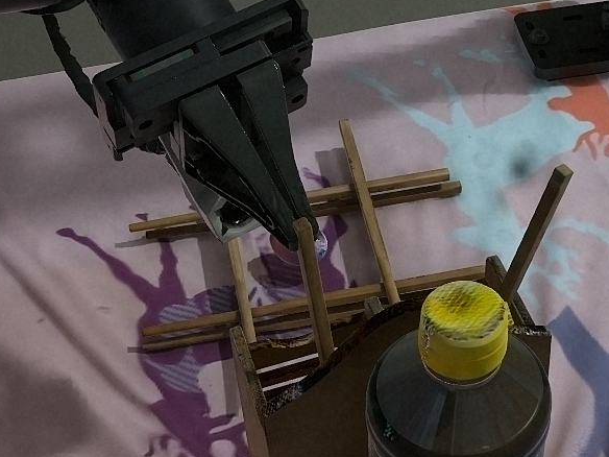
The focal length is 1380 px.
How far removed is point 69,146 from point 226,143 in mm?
407

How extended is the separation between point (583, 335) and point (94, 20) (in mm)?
1348

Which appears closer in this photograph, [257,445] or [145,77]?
[145,77]

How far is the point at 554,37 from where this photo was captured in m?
1.016

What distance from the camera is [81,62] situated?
6.468 feet

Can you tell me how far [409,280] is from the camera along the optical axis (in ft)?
2.798

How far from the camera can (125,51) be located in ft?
2.069

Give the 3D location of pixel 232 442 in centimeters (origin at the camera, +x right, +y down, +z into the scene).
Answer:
(-4.2, 12.4, 80.8)

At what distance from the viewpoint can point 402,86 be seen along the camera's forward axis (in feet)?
3.309

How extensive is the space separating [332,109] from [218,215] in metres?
0.316

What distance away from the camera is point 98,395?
2.743ft

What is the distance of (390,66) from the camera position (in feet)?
3.360

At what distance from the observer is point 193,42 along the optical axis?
0.607m

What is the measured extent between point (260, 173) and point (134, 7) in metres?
0.097

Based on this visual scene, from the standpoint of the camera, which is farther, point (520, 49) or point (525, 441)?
point (520, 49)

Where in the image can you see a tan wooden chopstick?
(313, 273)

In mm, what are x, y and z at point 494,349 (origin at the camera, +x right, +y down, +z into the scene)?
(72, 46, 516)
